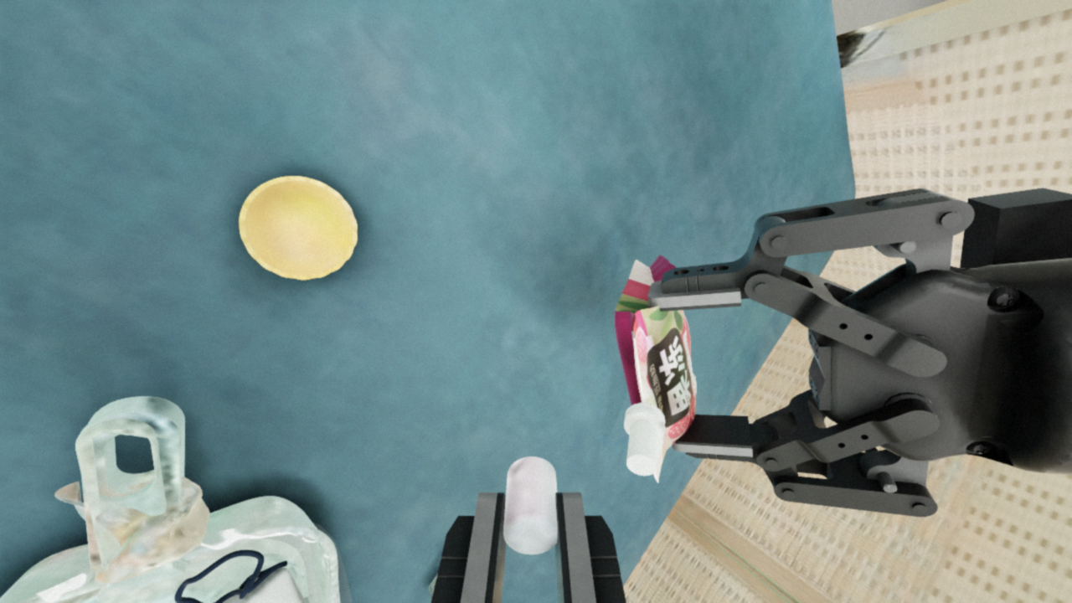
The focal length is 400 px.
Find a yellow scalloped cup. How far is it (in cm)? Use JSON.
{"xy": [311, 224], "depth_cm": 19.9}
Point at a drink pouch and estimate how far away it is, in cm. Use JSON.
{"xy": [650, 371], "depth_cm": 17.9}
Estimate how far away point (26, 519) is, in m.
0.17
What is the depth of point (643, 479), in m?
0.42
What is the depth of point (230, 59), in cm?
17.1
